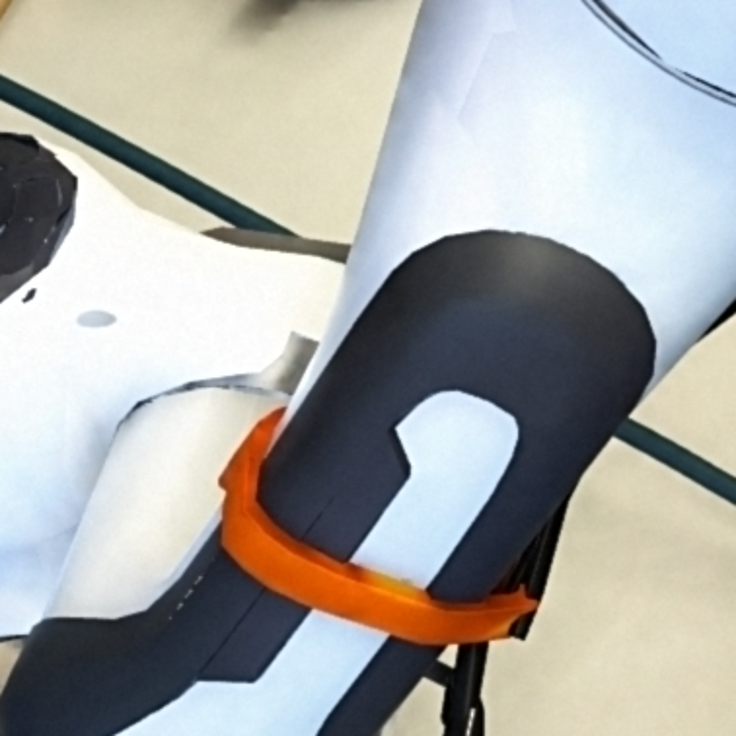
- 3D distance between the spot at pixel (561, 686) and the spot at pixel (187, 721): 15.7 in.
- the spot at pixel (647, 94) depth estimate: 30.1 in.
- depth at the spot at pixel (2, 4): 63.0 in.
